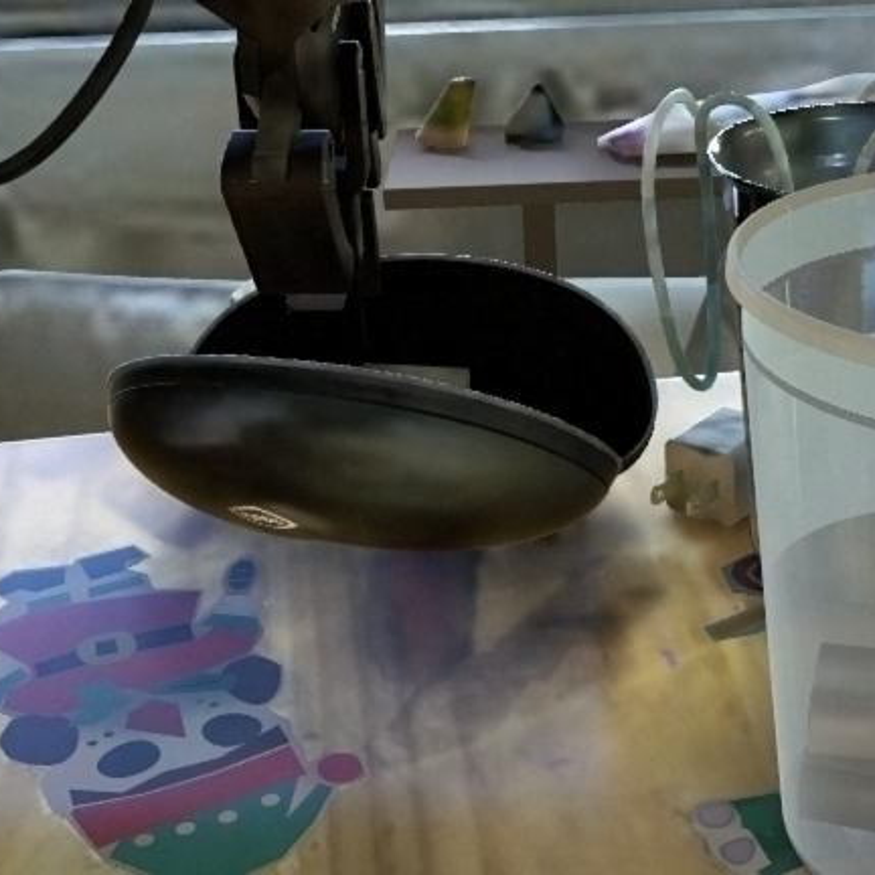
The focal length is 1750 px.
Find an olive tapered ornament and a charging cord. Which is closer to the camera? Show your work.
Olive tapered ornament: pixel (448, 106), depth ~ 201.6 cm
Charging cord: pixel (709, 254), depth ~ 51.6 cm
Depths: 51.6 < 201.6
Closer: charging cord
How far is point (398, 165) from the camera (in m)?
1.992
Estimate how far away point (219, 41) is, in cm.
210.3
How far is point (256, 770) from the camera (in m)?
0.431
